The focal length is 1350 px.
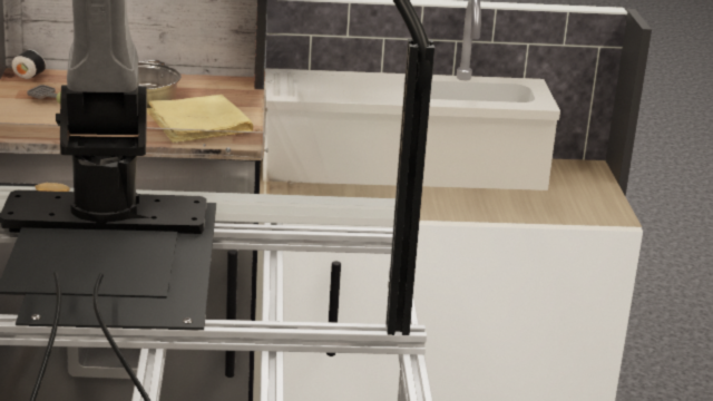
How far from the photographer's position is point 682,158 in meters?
3.164

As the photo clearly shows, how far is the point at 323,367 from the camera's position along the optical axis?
1.721 m

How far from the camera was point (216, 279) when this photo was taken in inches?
63.23

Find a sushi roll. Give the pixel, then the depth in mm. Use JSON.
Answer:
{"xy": [33, 62], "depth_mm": 1675}

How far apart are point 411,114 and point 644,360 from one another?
4.434ft

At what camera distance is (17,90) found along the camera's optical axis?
1.652m

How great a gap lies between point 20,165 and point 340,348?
1.766 feet

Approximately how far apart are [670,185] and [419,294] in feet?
4.855

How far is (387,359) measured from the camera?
172.1cm

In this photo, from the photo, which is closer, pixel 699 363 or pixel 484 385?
pixel 484 385

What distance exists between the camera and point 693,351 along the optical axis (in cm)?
235.8

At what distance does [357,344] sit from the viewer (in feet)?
3.908

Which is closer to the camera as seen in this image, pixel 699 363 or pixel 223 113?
pixel 223 113

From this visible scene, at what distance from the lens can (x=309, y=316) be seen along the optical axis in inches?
66.46

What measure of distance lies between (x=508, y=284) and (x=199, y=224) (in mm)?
502

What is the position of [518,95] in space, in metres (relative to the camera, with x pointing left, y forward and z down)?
(-0.215, 1.785, -0.140)

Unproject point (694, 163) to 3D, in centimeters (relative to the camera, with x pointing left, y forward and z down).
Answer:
(-79.0, 314.3, -8.7)

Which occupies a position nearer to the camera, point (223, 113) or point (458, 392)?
point (223, 113)
